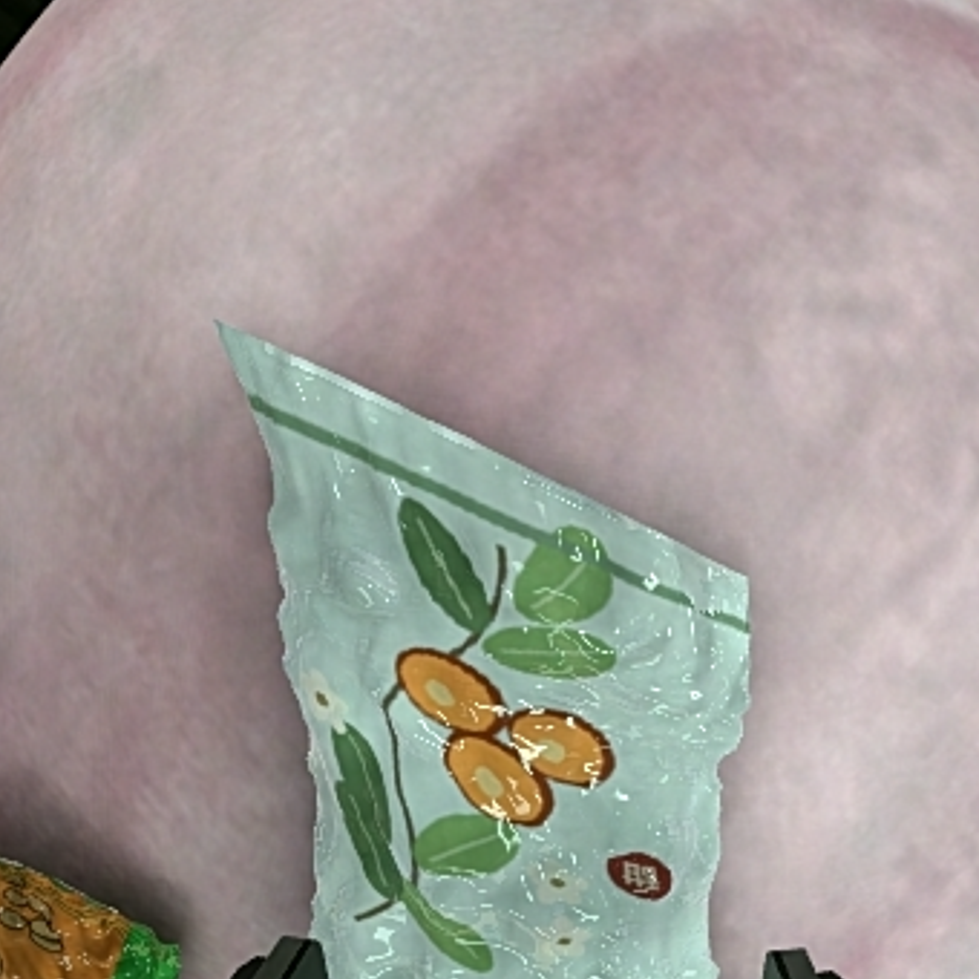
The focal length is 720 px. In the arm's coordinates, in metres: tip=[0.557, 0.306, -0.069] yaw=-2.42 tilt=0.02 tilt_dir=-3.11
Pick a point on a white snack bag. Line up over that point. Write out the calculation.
White snack bag: pixel (519, 919)
Where the gripper would land: (544, 944)
Gap right in the image ≈ -0.005 m
Gap up in the image ≈ 0.007 m
Image right, in the arm's axes = (cos(yaw), sin(yaw)) = (cos(-2.42), sin(-2.42)) = (-0.751, -0.661)
Image up, in the arm's axes = (-sin(yaw), cos(yaw)) = (0.661, -0.751)
Move = gap right · image right + gap up · image up = -0.005 · (-0.751, -0.661) + 0.007 · (0.661, -0.751) = (0.008, -0.002) m
Goal = tip + move = (0.557, 0.306) + (0.008, -0.002) = (0.565, 0.304) m
Length of the move = √(0.008² + (-0.002)²) = 0.008 m
Already lined up (within 0.02 m)? 0.008 < 0.02, so yes
